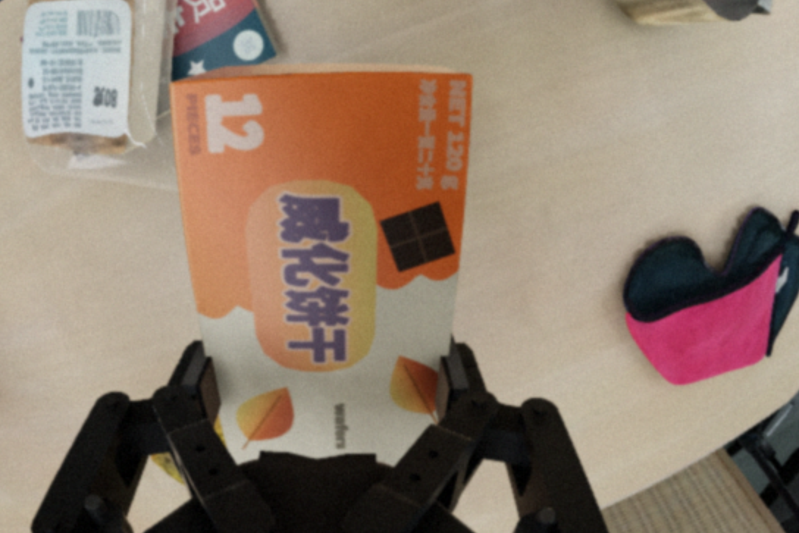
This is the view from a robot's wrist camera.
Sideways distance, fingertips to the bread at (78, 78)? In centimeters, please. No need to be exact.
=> 12 centimeters left
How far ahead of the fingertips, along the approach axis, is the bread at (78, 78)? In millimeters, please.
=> 52 millimeters
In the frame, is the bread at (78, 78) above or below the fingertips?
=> above
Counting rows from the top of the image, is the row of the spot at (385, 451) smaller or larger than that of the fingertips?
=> larger
